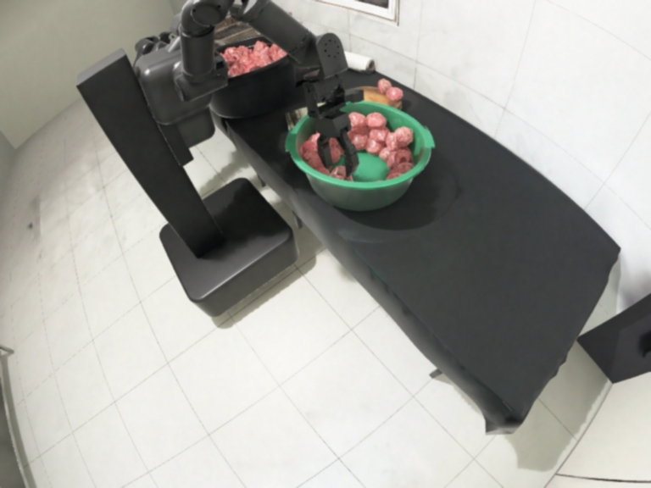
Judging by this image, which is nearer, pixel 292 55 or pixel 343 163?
pixel 292 55

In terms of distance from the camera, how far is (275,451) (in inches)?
49.13

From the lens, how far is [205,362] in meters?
1.505

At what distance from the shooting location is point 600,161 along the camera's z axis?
0.737m

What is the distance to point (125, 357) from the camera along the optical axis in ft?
5.004

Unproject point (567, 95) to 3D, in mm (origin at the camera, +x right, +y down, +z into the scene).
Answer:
(790, -485, 721)

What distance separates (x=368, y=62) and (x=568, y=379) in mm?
2011

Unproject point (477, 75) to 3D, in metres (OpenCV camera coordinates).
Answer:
(0.589, -0.651, 0.988)

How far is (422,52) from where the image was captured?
1.132 m

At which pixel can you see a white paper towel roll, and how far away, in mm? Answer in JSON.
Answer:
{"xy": [352, 59], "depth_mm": 1403}

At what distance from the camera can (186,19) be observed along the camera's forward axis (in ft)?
1.617

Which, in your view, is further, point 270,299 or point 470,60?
point 270,299

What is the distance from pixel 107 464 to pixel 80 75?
6.374 ft

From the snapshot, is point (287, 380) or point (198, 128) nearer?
point (198, 128)

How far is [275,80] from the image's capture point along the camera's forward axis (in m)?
1.187

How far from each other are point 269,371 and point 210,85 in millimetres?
1299

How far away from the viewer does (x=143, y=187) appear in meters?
1.019

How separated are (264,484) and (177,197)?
136.7cm
